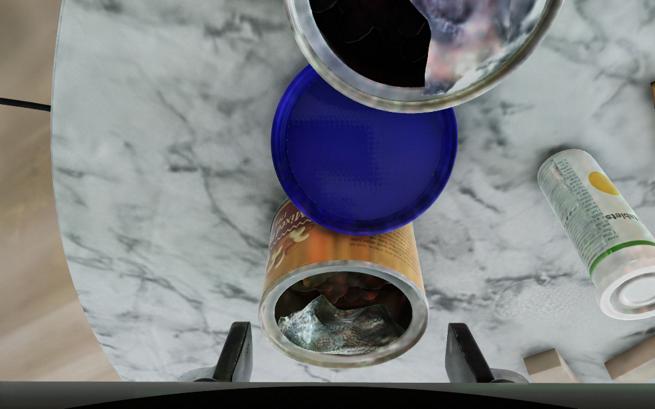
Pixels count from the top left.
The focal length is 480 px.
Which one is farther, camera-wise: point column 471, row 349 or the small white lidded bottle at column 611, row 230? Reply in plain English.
Looks like the small white lidded bottle at column 611, row 230.

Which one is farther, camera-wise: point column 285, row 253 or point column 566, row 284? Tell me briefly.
Looks like point column 566, row 284.

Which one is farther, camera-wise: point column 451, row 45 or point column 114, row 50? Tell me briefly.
Looks like point column 114, row 50.

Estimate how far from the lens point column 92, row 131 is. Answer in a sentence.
It's 24.3 centimetres away.

